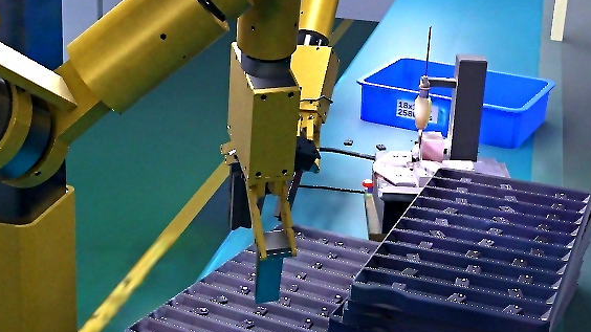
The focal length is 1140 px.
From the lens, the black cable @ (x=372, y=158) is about 1.67 m away.
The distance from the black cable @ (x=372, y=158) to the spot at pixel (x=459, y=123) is 0.21 m.
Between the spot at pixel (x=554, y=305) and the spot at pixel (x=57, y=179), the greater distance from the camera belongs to the spot at pixel (x=57, y=179).
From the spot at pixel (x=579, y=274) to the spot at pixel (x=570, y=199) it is 0.15 m.
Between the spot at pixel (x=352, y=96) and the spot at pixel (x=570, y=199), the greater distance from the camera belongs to the spot at pixel (x=352, y=96).
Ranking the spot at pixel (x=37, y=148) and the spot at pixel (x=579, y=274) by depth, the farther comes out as the spot at pixel (x=579, y=274).
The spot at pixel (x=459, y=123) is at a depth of 1.50 m.
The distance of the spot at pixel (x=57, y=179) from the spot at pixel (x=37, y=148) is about 0.74 m.
